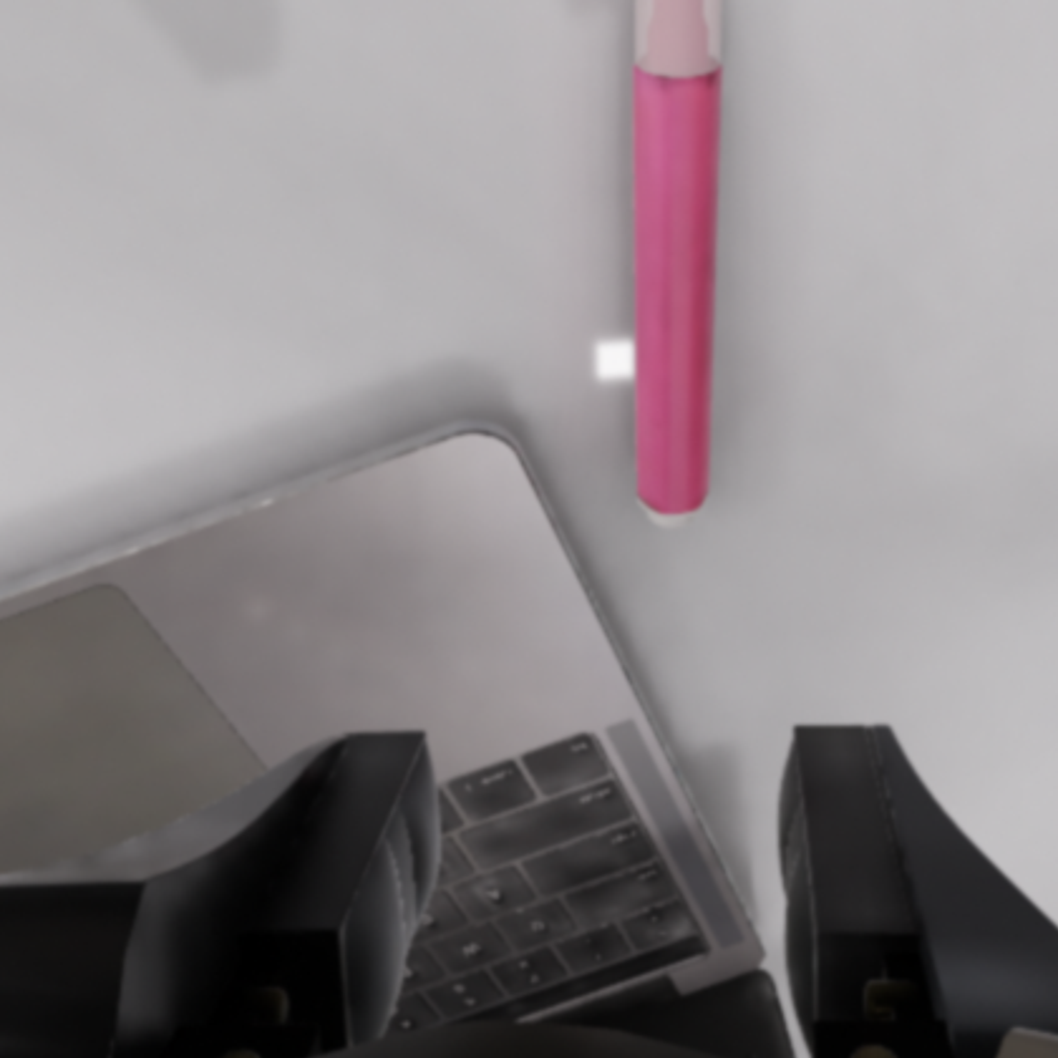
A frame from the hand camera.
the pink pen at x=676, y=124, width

15 millimetres

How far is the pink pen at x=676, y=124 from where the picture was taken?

213 millimetres

